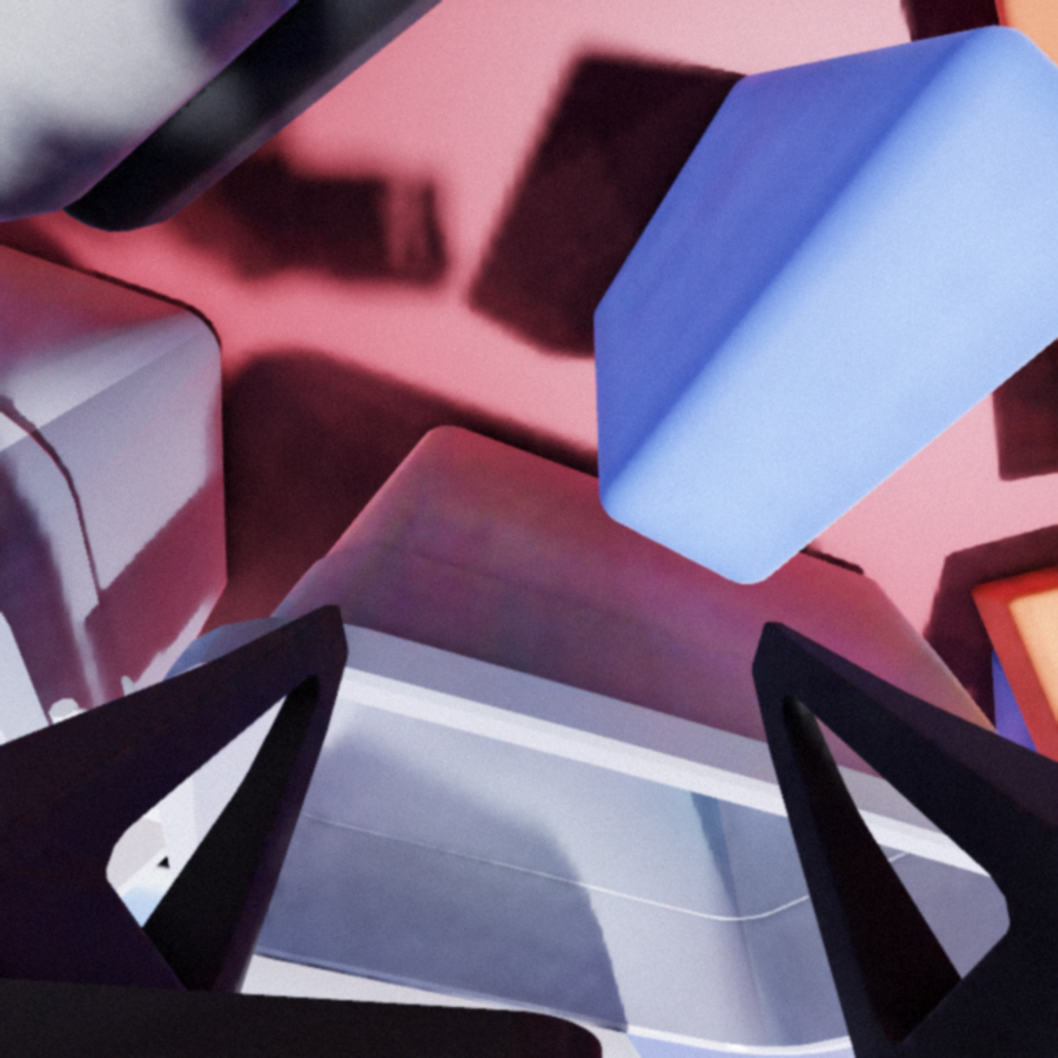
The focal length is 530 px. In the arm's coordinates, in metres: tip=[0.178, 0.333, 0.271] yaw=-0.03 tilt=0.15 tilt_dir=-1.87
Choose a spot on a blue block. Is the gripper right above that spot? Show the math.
Blue block: at (754, 328)
Spot straight below the gripper: (574, 282)
Error right in the picture ≈ 0.050 m
Error up in the picture ≈ 0.044 m (measured in the arm's xy plane; from this camera angle, the point appears below the landing spot)
Picture right, in the arm's axes = (cos(yaw), sin(yaw)) = (cos(-0.03), sin(-0.03)) = (1.000, -0.030)
Picture up, in the arm's axes = (-sin(yaw), cos(yaw)) = (0.030, 1.000)
Move = error right * picture right + error up * picture up = 0.050 * (1.000, -0.030) + 0.044 * (0.030, 1.000) = (0.051, 0.042) m
New position = tip + move = (0.178, 0.333) + (0.051, 0.042) = (0.229, 0.375) m
Length of the move = sqrt(0.051^2 + 0.042^2) = 0.066 m
Lined up (within 0.02 m)? 0.066 >= 0.02, so no
